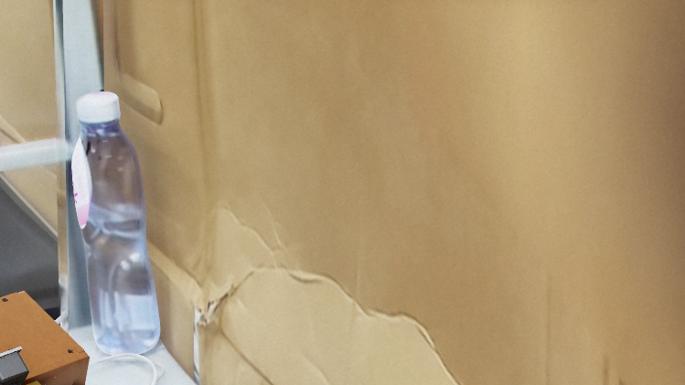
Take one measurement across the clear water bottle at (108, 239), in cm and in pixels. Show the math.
Real size ≈ 5.5 cm
Endpoints: (84, 242), (146, 235)
Size in pixels = √((146 − 84)² + (242 − 235)²) = 62 px
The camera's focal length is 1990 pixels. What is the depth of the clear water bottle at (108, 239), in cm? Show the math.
Distance = focal length × real size ÷ size in pixels = 1990 × 5.5 ÷ 62 = 176.5 cm
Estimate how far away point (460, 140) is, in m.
1.178
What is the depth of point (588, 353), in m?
1.026
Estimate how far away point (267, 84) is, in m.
1.493
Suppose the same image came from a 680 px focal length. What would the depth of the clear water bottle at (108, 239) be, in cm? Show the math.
Distance = focal length × real size ÷ size in pixels = 680 × 5.5 ÷ 62 = 60.3 cm
